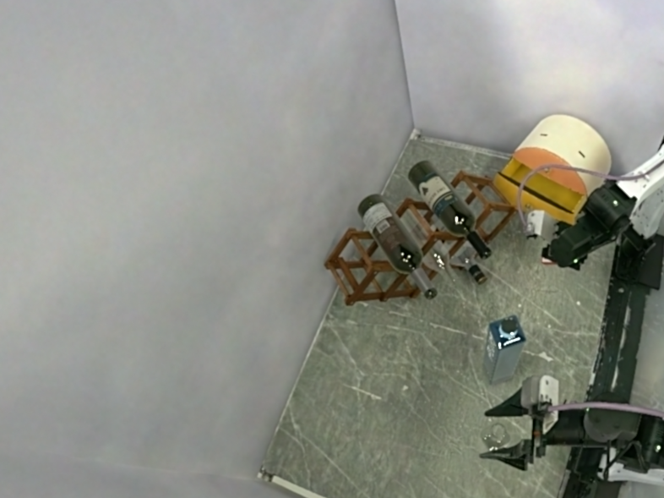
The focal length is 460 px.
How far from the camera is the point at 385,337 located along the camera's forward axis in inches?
45.43

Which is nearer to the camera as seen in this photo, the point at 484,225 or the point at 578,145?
the point at 578,145

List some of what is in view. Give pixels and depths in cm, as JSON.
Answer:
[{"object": "dark green wine bottle", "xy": [389, 231], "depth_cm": 101.0}, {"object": "blue square bottle", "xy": [500, 361], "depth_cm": 85.3}, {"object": "brown wooden wine rack", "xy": [351, 233], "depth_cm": 105.5}]

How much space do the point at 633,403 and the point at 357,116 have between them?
3.253 ft

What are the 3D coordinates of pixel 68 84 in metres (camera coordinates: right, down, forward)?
(-0.306, -0.194, 0.452)

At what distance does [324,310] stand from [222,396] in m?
0.423

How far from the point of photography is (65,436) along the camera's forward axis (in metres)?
0.540

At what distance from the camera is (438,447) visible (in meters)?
0.976

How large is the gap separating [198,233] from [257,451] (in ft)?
1.997

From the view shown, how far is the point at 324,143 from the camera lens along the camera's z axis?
1.015 meters

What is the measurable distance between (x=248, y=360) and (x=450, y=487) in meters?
0.543

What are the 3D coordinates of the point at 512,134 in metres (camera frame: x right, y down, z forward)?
(0.554, -0.374, 1.340)

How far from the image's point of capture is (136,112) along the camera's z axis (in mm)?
552

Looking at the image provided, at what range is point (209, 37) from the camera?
61.6 centimetres

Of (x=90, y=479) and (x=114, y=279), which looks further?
(x=114, y=279)

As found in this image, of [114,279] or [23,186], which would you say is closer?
[23,186]

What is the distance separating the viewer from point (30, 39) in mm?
388

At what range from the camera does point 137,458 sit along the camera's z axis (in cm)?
68.4
